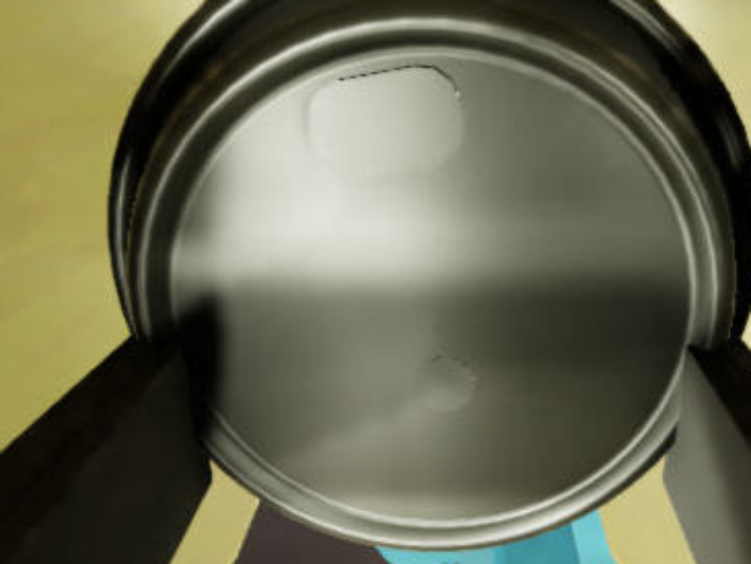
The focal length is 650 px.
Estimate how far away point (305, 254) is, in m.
0.076
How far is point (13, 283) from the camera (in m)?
0.082
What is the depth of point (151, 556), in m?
0.074
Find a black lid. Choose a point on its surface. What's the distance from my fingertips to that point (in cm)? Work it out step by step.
Where the fingertips would meet: pixel (435, 414), depth ≈ 8.7 cm
Black lid: pixel (371, 171), depth ≈ 7.0 cm
Forward = object depth - fingertip depth = 7.0 - 8.7 = -1.7 cm
Right of the fingertips ≈ -0.6 cm
Down from the fingertips ≈ -2.9 cm
Straight-line distance = sqrt(forward^2 + right^2 + down^2) = sqrt((-1.7)^2 + (-0.6)^2 + (-2.9)^2) = 3.4 cm
